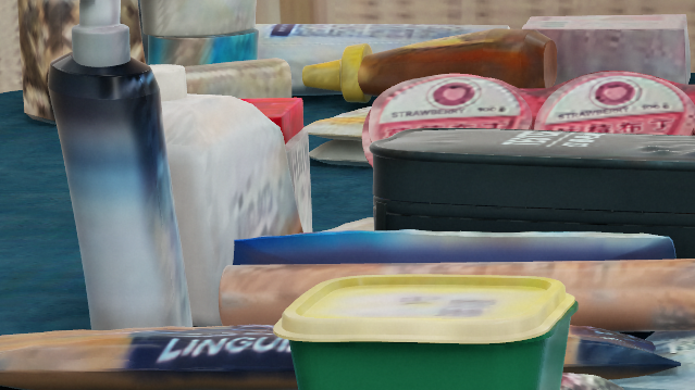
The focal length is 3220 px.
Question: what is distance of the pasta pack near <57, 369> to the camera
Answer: Around 117 cm.

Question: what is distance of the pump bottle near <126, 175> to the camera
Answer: Around 123 cm.

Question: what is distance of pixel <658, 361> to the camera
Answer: Around 114 cm.

